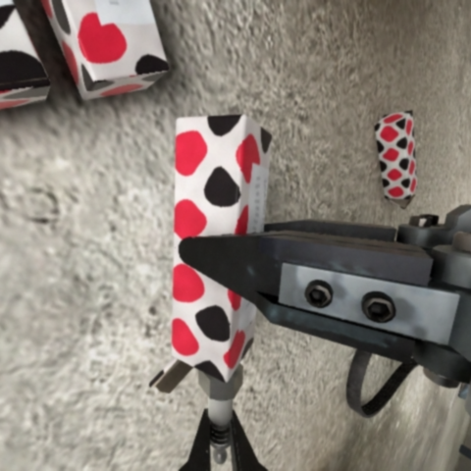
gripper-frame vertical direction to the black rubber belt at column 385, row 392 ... Down
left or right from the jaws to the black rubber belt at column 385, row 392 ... Right
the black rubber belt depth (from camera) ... 39.4 cm
